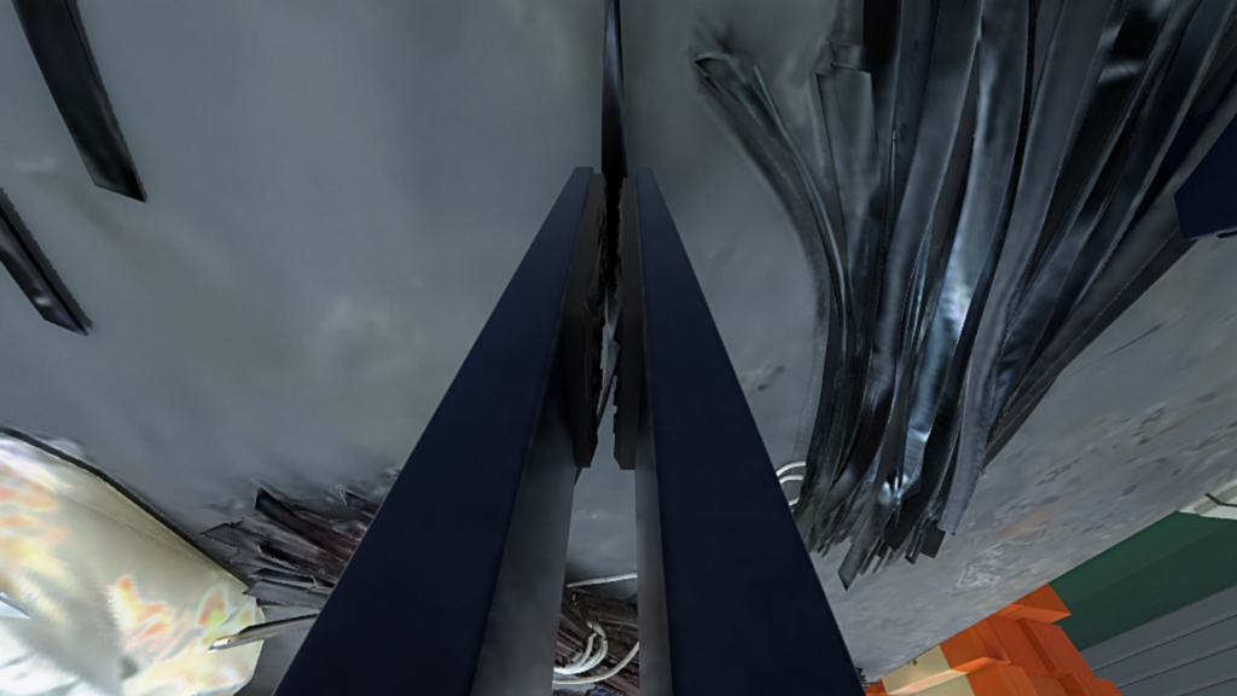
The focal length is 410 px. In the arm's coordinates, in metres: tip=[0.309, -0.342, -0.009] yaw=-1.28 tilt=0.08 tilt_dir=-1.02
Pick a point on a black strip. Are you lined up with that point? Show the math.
Black strip: pixel (102, 155)
Where the gripper would land: (609, 204)
Offset right in the picture ≈ -0.109 m
Offset up in the picture ≈ 0.012 m
Picture right, in the arm's axes = (cos(yaw), sin(yaw)) = (cos(-1.28), sin(-1.28)) = (0.287, -0.958)
Picture up, in the arm's axes = (-sin(yaw), cos(yaw)) = (0.958, 0.287)
Move = offset right × picture right + offset up × picture up = -0.109 × (0.287, -0.958) + 0.012 × (0.958, 0.287) = (-0.020, 0.108) m
Goal = tip + move = (0.309, -0.342) + (-0.020, 0.108) = (0.289, -0.234) m
Distance to move = √((-0.020)² + 0.108²) = 0.110 m
Lined up (within 0.02 m)? 0.110 ≥ 0.02, so no
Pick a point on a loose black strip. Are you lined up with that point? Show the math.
Loose black strip: pixel (42, 297)
Where the gripper would land: (609, 204)
Offset right in the picture ≈ -0.148 m
Offset up in the picture ≈ -0.023 m
Picture right, in the arm's axes = (cos(yaw), sin(yaw)) = (cos(-1.28), sin(-1.28)) = (0.287, -0.958)
Picture up, in the arm's axes = (-sin(yaw), cos(yaw)) = (0.958, 0.287)
Move = offset right × picture right + offset up × picture up = -0.148 × (0.287, -0.958) + (-0.023) × (0.958, 0.287) = (-0.065, 0.135) m
Goal = tip + move = (0.309, -0.342) + (-0.065, 0.135) = (0.244, -0.207) m
Distance to move = √((-0.065)² + 0.135²) = 0.150 m
Lined up (within 0.02 m)? 0.150 ≥ 0.02, so no
